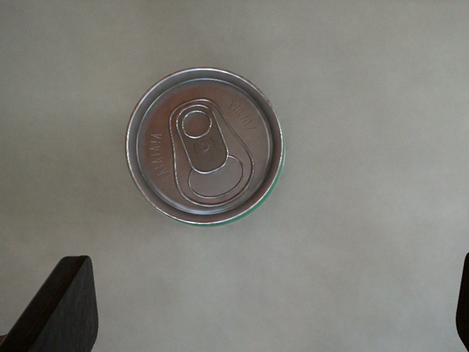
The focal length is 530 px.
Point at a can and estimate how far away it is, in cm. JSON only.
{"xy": [220, 167], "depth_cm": 18.2}
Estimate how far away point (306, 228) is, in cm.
28.3
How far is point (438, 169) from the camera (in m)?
0.285
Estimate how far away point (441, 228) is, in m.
0.284
